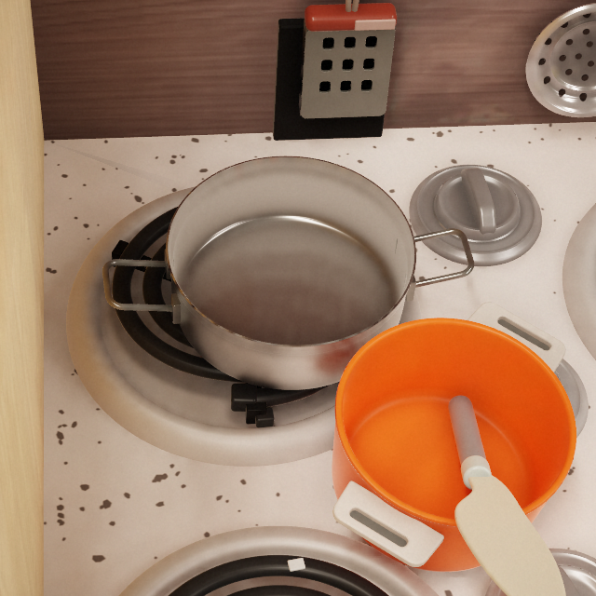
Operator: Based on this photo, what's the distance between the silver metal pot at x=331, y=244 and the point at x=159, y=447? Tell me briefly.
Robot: They're about 10.9 cm apart.
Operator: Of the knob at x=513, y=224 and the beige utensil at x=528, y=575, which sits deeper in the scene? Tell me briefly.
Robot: The knob is further.
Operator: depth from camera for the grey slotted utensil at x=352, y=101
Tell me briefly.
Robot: About 70.0 cm from the camera.
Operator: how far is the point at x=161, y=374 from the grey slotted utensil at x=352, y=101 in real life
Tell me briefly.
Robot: Approximately 14.6 cm.
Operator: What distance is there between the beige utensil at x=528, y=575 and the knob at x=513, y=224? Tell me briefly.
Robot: Around 21.3 cm.
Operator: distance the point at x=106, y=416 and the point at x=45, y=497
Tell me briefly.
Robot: Close to 4.1 cm.
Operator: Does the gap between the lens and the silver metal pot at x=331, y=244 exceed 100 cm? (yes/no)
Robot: no
